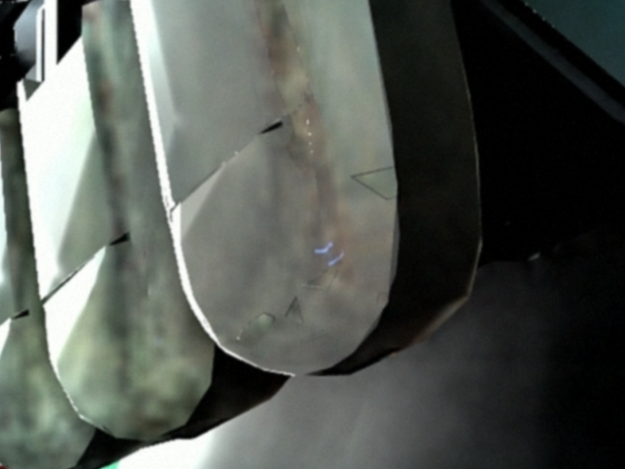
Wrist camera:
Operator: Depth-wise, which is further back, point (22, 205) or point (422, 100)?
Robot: point (22, 205)
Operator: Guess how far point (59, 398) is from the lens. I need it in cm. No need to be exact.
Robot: 8 centimetres
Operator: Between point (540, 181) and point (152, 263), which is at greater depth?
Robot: point (540, 181)
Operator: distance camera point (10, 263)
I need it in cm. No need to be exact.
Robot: 8 centimetres
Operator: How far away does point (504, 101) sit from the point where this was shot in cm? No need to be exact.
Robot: 8 centimetres
